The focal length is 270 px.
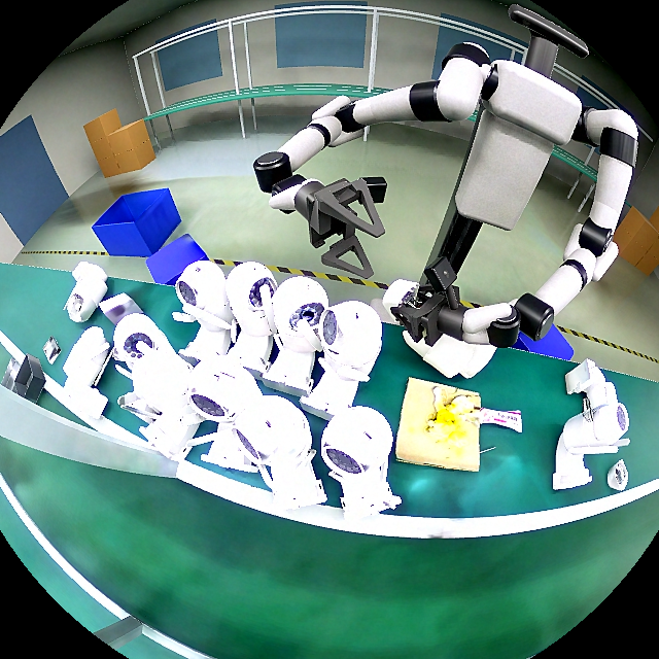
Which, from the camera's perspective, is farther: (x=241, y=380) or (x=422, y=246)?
(x=422, y=246)

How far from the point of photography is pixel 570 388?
18.89 inches

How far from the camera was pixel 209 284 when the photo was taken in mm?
426

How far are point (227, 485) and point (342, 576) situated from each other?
274 millimetres

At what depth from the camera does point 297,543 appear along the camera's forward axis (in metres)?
0.367

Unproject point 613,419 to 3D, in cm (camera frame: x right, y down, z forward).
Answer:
(53.8, 17.1, 27.3)

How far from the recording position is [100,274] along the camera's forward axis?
606 mm

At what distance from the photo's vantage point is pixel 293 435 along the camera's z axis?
12.00 inches

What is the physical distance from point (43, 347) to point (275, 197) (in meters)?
0.923

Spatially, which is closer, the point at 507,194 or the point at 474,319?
the point at 474,319

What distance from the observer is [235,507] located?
0.397 metres

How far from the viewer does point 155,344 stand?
1.320 ft

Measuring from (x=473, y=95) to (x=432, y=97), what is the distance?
7.5 cm

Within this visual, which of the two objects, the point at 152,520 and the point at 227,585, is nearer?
the point at 227,585

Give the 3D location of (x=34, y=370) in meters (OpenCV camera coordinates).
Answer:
(-0.895, 0.123, 0.437)

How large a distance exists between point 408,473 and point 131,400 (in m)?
0.503

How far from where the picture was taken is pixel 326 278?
167.9 cm

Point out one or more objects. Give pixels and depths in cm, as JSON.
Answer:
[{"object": "tan slab", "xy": [456, 440], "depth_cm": 44.9}]
